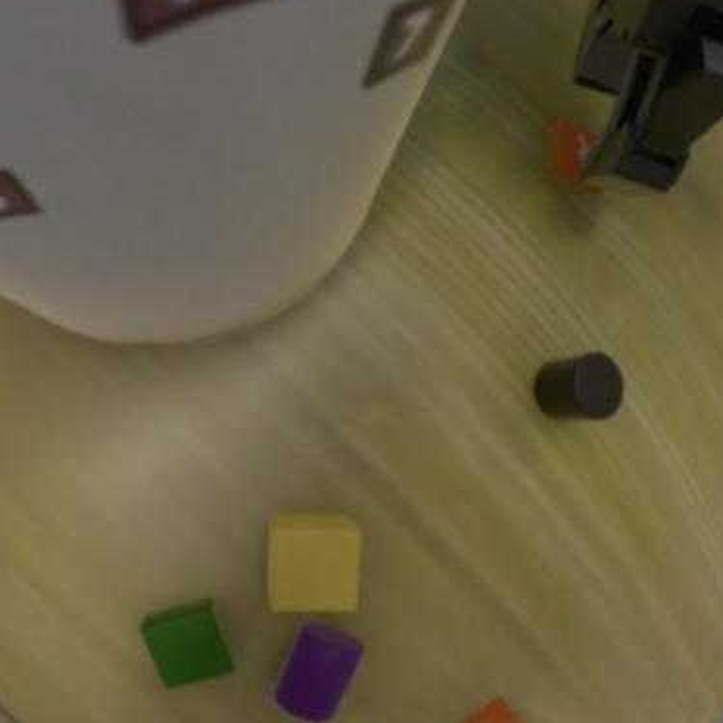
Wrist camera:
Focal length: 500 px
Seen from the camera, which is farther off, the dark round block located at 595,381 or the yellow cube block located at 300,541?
dark round block
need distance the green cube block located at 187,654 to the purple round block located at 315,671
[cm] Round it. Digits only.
5
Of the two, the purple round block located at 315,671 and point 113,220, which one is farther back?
purple round block located at 315,671
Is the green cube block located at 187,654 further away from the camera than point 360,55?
yes
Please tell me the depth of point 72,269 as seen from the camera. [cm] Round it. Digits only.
9
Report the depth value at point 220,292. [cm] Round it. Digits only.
14
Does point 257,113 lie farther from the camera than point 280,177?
no
